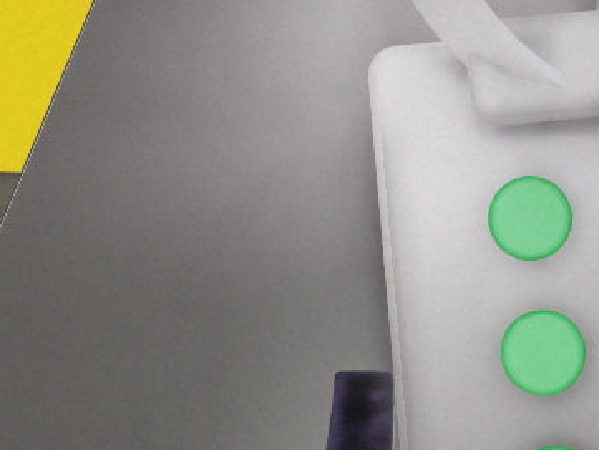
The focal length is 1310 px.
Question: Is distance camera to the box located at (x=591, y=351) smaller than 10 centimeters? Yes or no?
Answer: no

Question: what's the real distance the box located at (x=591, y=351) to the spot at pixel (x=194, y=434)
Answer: Around 8.2 centimeters, point to point.

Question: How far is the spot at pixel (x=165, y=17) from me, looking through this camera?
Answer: Somewhere near 25.9 centimeters.

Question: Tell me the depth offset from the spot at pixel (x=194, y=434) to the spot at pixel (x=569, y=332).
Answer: Around -4.4 centimeters, I think.

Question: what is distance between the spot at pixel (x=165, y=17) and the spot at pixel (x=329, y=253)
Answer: roughly 5.7 centimeters

